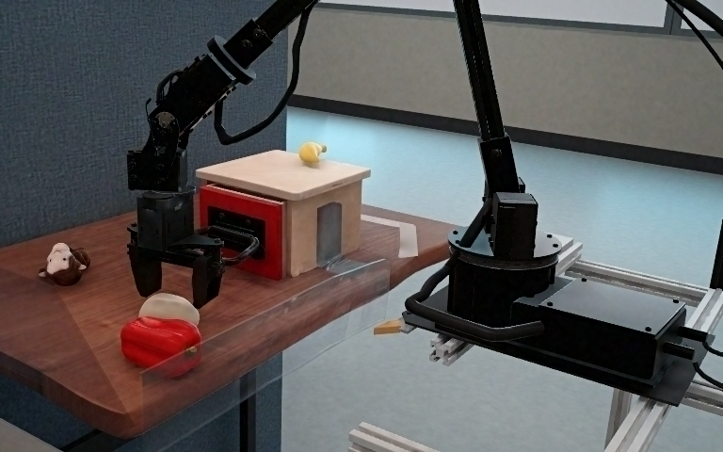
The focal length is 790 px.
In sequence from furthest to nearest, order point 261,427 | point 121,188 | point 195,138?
point 261,427, point 195,138, point 121,188

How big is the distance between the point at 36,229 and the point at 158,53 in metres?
0.289

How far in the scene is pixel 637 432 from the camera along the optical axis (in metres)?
0.582

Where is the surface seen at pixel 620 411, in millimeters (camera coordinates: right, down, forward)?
(324, 231, 990)

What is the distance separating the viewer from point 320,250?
91.5cm

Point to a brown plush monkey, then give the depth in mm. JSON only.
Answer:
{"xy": [70, 266], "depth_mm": 823}

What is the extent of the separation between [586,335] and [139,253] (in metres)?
0.397

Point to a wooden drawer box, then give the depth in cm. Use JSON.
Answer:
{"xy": [266, 171], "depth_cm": 92.3}

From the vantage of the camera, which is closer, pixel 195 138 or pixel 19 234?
pixel 19 234

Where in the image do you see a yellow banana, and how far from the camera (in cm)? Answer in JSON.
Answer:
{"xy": [308, 152], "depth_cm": 95.1}

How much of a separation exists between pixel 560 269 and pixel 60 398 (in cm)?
56.0

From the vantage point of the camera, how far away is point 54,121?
3.148ft

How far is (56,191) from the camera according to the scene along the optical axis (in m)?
0.983

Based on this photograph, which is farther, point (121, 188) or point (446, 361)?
point (121, 188)

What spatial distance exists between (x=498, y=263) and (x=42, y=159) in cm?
59.3

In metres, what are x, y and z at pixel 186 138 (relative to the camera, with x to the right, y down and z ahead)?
(-0.156, -0.078, 0.708)

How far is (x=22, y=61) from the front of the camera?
90.7cm

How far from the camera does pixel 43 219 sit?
0.975 meters

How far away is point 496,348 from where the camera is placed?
2.214 feet

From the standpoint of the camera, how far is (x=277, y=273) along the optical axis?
2.848 ft
